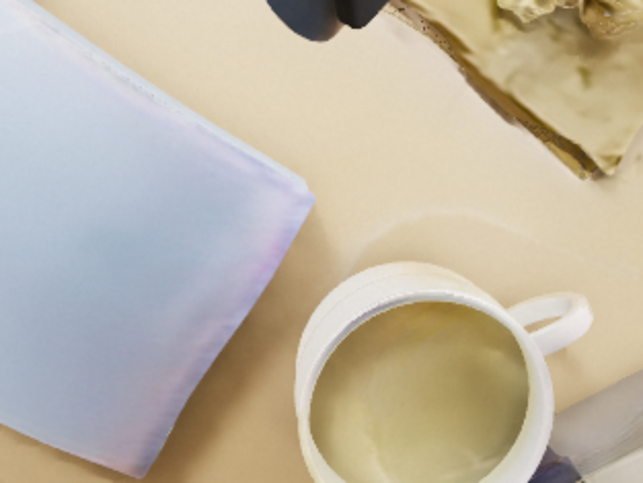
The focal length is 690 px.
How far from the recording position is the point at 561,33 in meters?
0.26

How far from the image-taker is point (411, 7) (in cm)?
25.6

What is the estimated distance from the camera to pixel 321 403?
239 mm

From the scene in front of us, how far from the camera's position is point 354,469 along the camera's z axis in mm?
242

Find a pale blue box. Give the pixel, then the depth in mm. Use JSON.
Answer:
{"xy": [93, 247], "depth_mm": 240}

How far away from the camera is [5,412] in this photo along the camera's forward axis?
249 mm

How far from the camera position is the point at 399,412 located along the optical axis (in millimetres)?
240

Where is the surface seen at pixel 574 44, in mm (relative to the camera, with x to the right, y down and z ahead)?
(97, -74, 257)

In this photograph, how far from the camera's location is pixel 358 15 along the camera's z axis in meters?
0.09

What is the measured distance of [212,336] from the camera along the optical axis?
24.9cm

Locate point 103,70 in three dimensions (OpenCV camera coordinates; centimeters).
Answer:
(-6.5, -5.1, 22.7)
